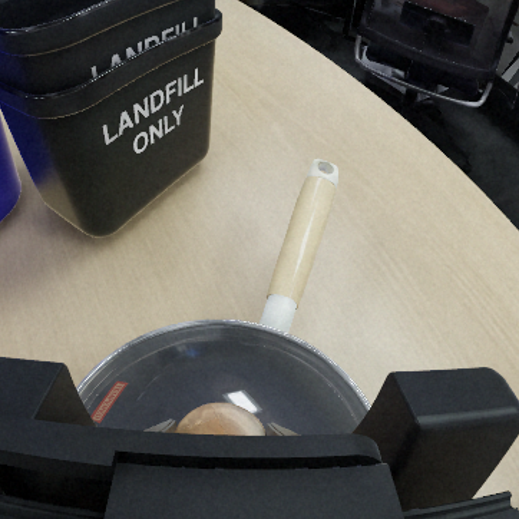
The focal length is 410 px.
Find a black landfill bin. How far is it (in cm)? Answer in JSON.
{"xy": [109, 129], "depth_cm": 27.4}
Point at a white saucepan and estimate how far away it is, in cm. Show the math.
Pixel: (294, 268)
Endpoints: (283, 239), (317, 250)
Apparent span = sqrt((317 - 283)^2 + (250 - 239)^2) = 36 px
Physical span ≈ 2.4 cm
Distance from the camera = focal length * physical span / apparent span = 410 * 2.4 / 36 = 27.3 cm
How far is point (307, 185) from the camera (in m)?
0.288
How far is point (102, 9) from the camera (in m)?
0.200
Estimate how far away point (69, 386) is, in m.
0.054
